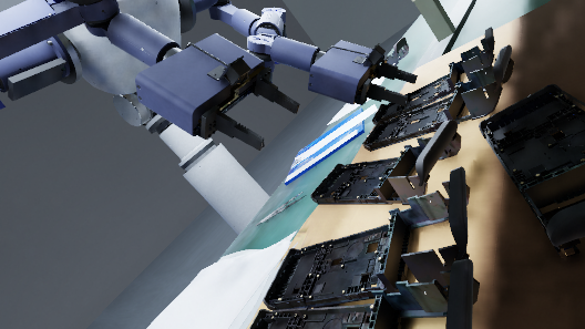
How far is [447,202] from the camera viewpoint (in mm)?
271

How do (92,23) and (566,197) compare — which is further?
(92,23)

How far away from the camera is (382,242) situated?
11.92 inches

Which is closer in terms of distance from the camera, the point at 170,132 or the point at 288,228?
the point at 288,228

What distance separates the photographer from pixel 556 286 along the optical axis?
17.8 centimetres

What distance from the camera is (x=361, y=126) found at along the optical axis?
0.67 meters

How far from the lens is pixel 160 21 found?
2.991ft

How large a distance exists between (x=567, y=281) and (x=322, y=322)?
0.562 feet

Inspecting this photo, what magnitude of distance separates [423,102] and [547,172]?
295 mm

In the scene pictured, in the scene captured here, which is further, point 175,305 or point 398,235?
point 175,305

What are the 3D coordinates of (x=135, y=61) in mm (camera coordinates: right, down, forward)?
(-406, -268, 890)

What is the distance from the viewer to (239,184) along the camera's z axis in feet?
3.55

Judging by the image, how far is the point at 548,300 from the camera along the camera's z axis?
175mm

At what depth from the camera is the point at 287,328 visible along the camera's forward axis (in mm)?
289

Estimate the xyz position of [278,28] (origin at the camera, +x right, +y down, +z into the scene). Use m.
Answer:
(-0.031, -0.318, 0.781)

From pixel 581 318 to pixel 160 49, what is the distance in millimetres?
477

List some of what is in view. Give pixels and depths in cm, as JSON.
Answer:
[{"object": "white sheet", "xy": [207, 325], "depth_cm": 36.4}, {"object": "white strip", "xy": [315, 150], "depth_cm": 76.4}, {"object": "black plastic housing", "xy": [315, 289], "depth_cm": 31.1}]

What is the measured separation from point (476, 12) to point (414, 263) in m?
0.94
